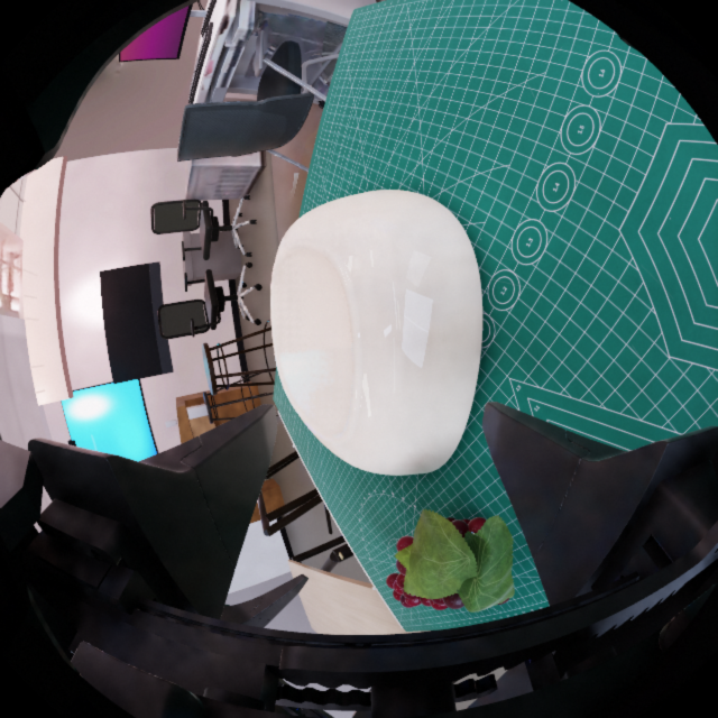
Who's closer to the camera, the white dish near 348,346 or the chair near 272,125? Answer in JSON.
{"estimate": "white dish"}
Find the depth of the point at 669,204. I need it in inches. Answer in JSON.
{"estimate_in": 3.0}
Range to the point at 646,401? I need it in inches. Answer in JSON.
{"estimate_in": 4.0}
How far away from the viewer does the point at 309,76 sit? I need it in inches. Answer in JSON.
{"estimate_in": 50.3}
